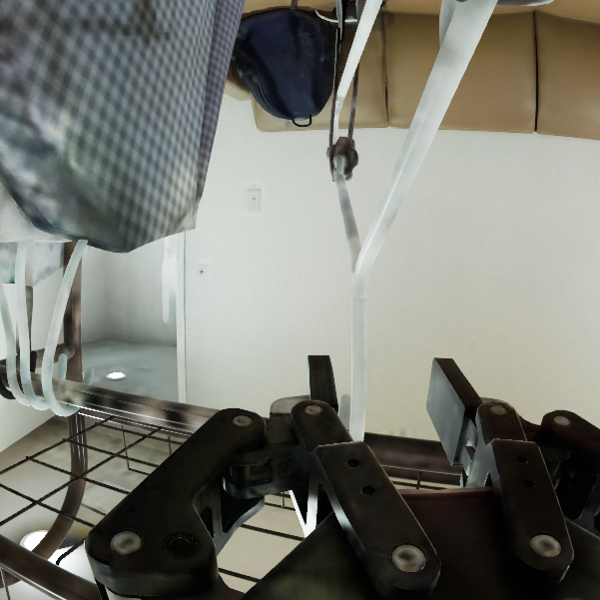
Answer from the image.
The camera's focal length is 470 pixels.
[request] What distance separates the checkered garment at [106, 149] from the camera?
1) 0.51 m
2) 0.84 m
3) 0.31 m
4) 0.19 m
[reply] 3
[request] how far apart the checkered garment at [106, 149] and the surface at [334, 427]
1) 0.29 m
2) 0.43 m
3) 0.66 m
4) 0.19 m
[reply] 1
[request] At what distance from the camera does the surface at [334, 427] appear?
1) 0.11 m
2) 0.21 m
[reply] 1
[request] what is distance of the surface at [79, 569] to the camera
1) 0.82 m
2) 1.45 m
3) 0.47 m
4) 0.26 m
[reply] 2
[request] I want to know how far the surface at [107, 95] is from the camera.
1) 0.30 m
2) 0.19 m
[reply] 1
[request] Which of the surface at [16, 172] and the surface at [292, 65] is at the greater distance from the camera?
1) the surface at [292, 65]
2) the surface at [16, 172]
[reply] 1
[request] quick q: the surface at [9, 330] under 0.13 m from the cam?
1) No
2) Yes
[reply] 1
